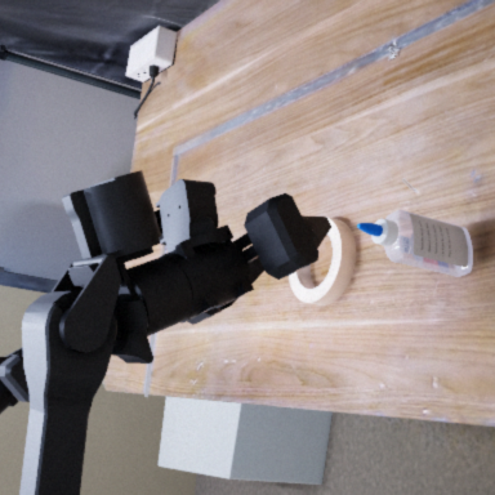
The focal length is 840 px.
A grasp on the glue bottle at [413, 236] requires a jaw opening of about 0.05 meters.
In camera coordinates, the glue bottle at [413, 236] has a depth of 0.86 meters.
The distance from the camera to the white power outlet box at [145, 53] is 1.72 meters.
